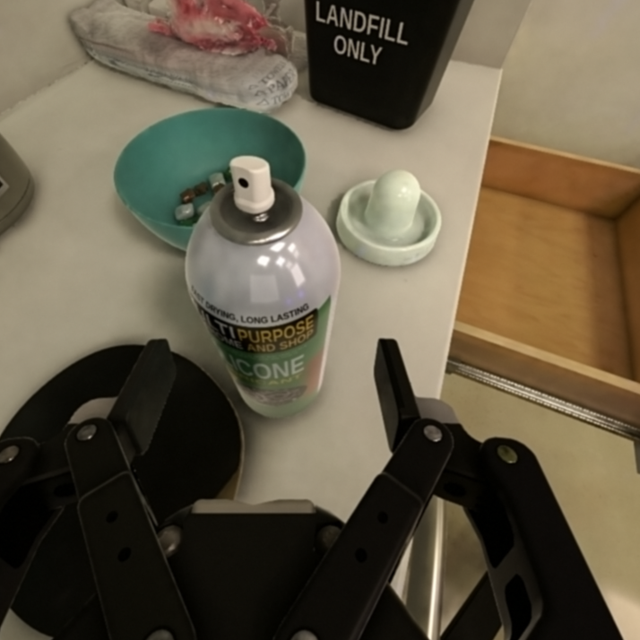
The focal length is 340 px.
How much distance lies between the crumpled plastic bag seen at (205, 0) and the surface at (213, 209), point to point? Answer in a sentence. A straight line from the crumpled plastic bag seen at (205, 0) to the surface at (213, 209) would be 457 mm long.
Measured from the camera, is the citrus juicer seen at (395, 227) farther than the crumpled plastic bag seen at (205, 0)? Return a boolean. false
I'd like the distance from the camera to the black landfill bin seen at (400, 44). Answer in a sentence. The distance between the lens and the black landfill bin seen at (400, 44) is 332 mm.
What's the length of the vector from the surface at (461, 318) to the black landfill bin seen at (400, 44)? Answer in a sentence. distance from the surface at (461, 318) to the black landfill bin seen at (400, 44) is roughly 348 mm
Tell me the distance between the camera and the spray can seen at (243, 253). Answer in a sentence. Measured from the camera, the spray can seen at (243, 253) is 108 mm away.
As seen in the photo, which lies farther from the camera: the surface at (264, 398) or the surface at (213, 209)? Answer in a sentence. Between the surface at (264, 398) and the surface at (213, 209), the more distant from the lens is the surface at (264, 398).
